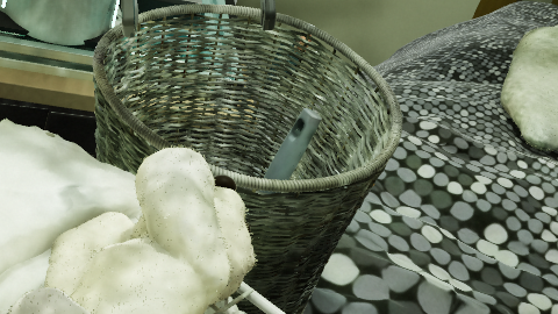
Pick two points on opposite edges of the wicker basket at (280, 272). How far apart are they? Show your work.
Actual size ≈ 28.1 cm
Edge pixels: (114, 27), (356, 210)
Size in pixels = √((356 − 114)² + (210 − 27)²) = 303 px
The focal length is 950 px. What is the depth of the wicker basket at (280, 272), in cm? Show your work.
Distance = focal length × actual size / size in pixels = 950 × 28.1 / 303 = 88.1 cm
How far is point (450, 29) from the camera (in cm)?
205.2
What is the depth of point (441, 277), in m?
1.128
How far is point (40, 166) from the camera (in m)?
0.543
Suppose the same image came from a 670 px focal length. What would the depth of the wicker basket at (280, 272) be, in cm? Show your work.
Distance = focal length × actual size / size in pixels = 670 × 28.1 / 303 = 62.1 cm
